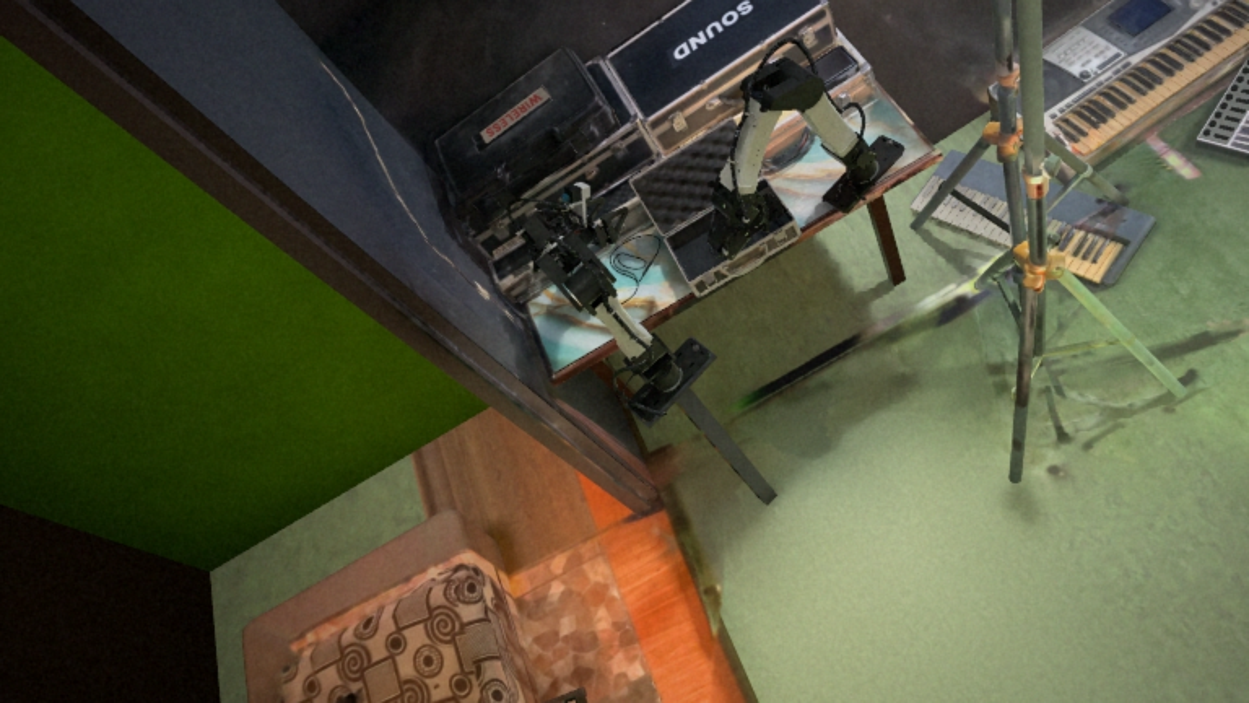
What depth would a depth sensor at the camera report for the tripod stand at pixel x=1007, y=148 (meters)?
=> ~2.03 m
How far does the tripod stand at pixel x=1007, y=148 sit from the black carry case at pixel x=542, y=135 (meters)?
=> ~1.06 m
Next: overall length of the black carry case at pixel x=542, y=135. (in meters)
=> ~0.41 m
Report the depth value at the black carry case at pixel x=542, y=135. (in meters)
=> ~1.98 m
